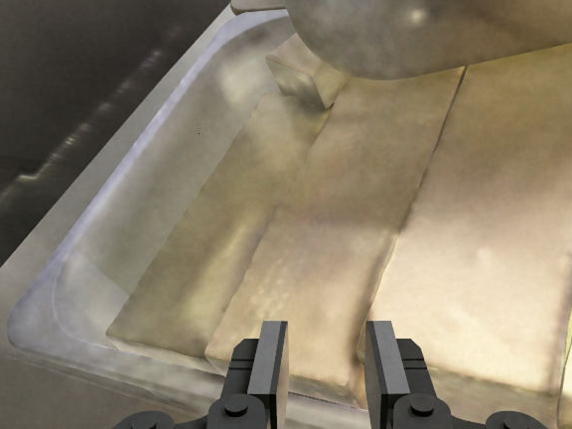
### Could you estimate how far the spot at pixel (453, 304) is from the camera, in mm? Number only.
252

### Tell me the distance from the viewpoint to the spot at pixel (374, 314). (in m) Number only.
0.263

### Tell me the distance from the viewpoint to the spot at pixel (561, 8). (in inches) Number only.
11.5

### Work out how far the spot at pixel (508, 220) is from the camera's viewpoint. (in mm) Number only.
273

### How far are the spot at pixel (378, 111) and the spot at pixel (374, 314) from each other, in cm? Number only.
13.6

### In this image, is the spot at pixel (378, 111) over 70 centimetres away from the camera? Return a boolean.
false

